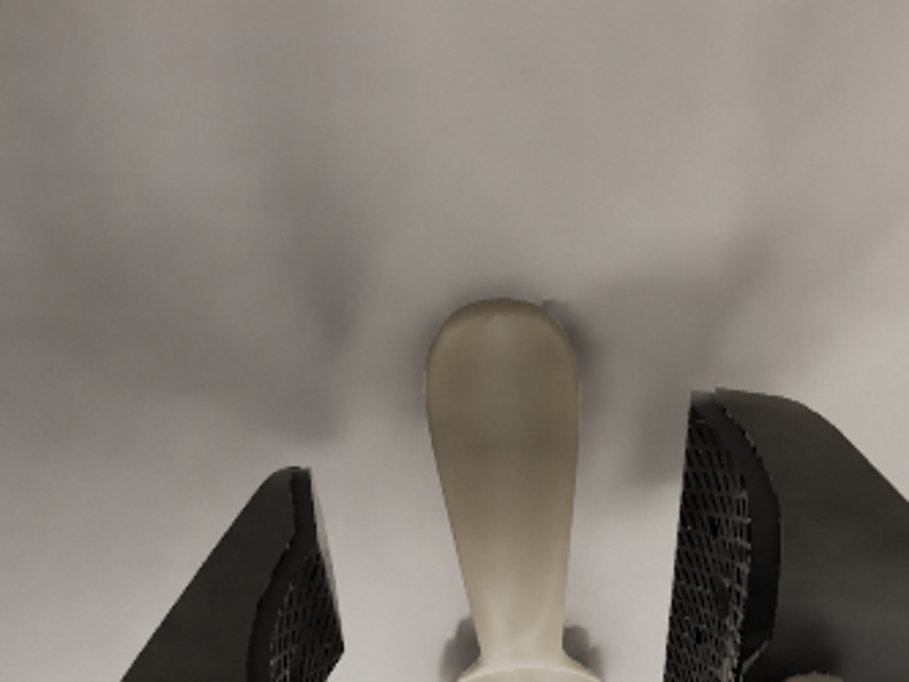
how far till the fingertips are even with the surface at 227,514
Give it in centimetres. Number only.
1.6
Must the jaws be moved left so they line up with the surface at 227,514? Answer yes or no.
yes
